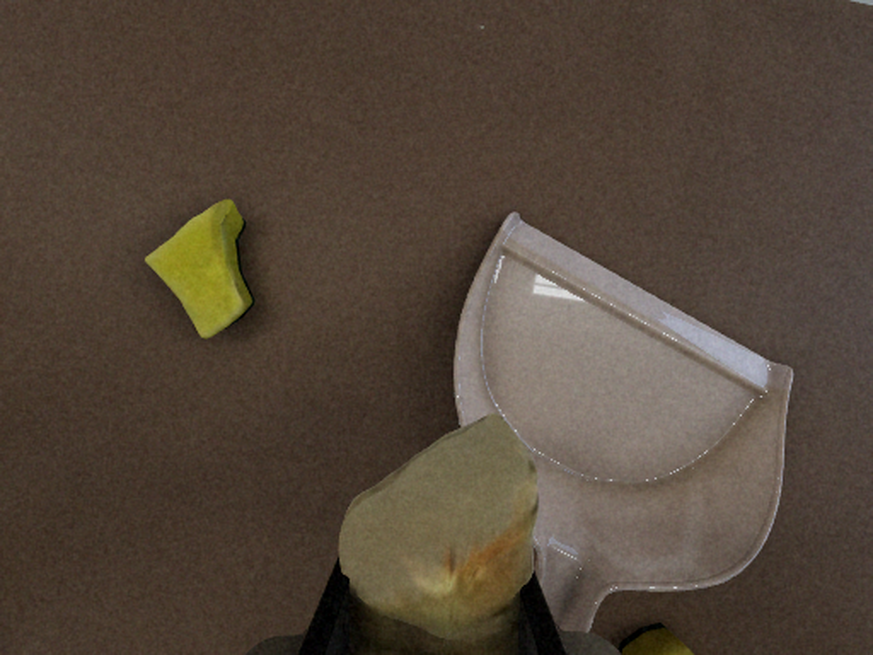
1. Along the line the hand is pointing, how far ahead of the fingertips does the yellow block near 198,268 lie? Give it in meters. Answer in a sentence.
The yellow block near 198,268 is 0.093 meters ahead.
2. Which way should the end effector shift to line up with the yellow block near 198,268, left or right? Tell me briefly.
My answer: left.
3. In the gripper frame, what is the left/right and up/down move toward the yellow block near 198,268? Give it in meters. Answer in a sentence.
You'd move 0.144 meters to the left and 0.113 meters up.
